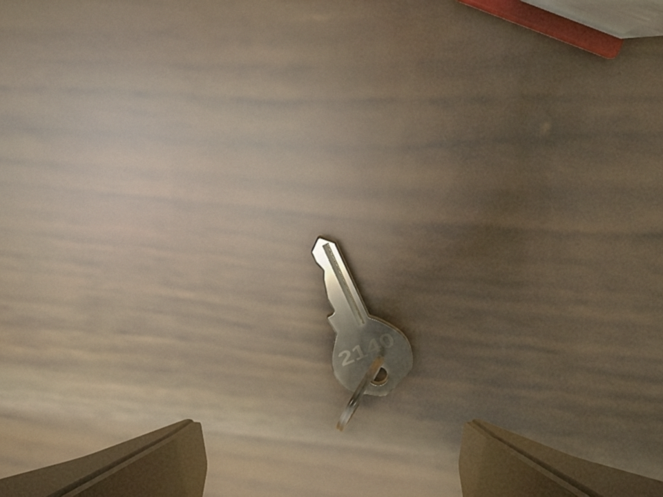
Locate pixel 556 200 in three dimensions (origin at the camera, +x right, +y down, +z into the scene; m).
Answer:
(0.049, -0.010, 0.166)

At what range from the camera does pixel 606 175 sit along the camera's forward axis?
0.539 feet

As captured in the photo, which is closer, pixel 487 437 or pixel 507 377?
pixel 487 437

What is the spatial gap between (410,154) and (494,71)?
2.5cm

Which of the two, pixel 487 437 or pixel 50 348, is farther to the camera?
pixel 50 348

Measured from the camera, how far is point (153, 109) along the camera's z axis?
16.6 centimetres

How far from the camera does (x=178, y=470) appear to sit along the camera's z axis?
10.8cm

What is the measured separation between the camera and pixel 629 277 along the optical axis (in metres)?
0.169

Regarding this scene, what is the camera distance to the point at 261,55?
6.39 inches

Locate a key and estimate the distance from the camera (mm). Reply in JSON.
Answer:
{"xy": [387, 351], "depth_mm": 173}

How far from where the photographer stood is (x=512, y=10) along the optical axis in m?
0.154

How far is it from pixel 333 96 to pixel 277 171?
0.020 meters

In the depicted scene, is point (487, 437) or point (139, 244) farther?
point (139, 244)

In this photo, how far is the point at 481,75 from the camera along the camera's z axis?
0.161m

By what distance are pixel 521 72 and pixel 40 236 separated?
0.112 m

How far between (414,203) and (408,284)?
19 millimetres

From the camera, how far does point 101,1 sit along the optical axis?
0.162m

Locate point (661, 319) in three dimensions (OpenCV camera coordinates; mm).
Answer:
(74, 16, 171)
